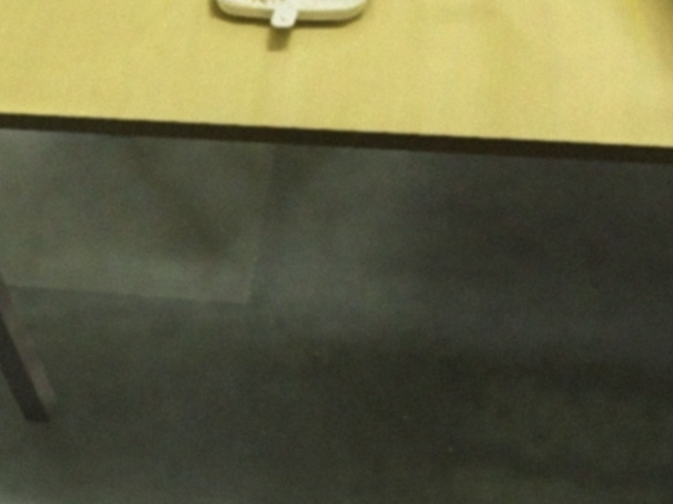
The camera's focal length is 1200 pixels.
**Camera distance of the surface at [667, 443] (metres)?**
Around 1.72 metres.

**From where the camera sits, does the surface at [459, 235] lie nearer than the white divided dish near [273, 13]? (Y/N)**
N

**I'd like to know which is nearer the camera: the surface at [284, 253] or the surface at [649, 62].**
That's the surface at [649, 62].

**How far does the white divided dish near [273, 13] sit from the surface at [649, 62] (metres)?**
Estimated: 0.36 metres.

**Camera-to-surface at [430, 222] range (metres)?**
Roughly 1.96 metres from the viewpoint.

